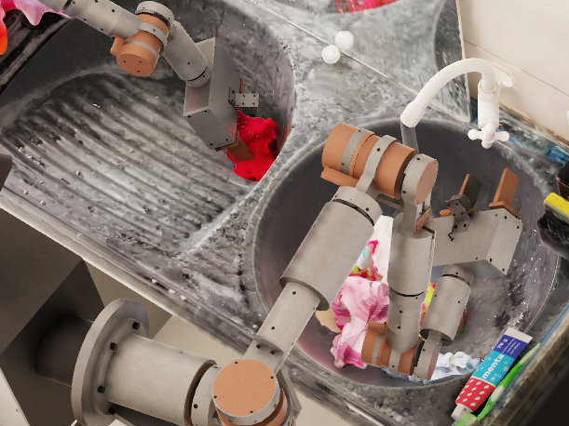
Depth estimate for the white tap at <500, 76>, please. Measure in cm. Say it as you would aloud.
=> Four hundred thirty-five centimetres
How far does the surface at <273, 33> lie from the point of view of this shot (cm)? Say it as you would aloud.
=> Four hundred sixty centimetres
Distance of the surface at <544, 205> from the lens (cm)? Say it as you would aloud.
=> Four hundred twenty-six centimetres
